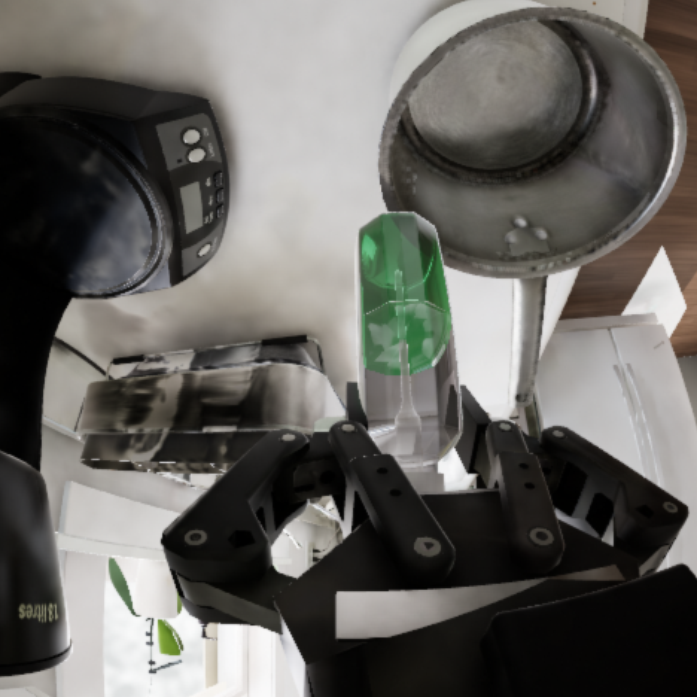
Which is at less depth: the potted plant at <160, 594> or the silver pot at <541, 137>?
the silver pot
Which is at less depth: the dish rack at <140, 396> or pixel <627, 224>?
pixel <627, 224>
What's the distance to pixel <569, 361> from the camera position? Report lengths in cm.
182.2 centimetres
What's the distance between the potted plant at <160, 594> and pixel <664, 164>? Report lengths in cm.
83.1 centimetres
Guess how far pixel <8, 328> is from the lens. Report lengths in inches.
9.1 inches
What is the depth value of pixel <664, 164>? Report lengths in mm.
143 millimetres
